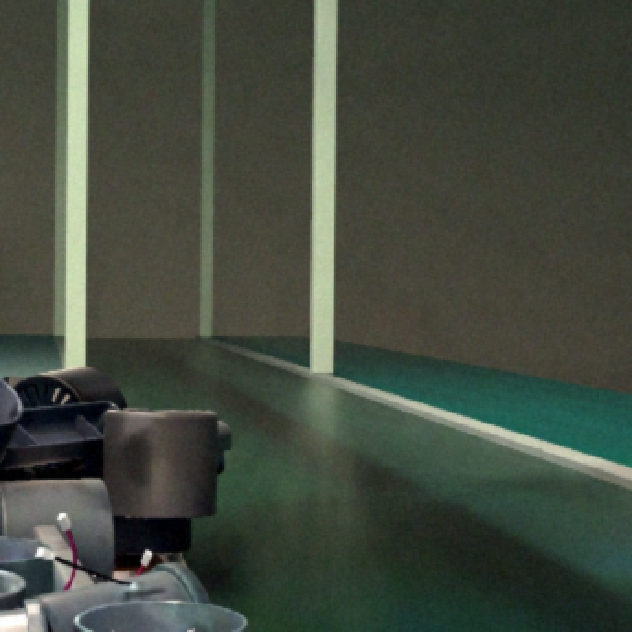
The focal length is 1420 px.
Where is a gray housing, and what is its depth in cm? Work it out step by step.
Location: (182, 484)
Edges: (103, 463), (216, 463)
Span in pixels = 216 - 103 = 113 px
Real span: about 6.0 cm
Depth = focal length * real span / span in pixels = 1420 * 6.0 / 113 = 75.4 cm
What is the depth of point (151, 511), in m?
0.73
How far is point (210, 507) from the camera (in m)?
0.74
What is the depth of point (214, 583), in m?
0.79
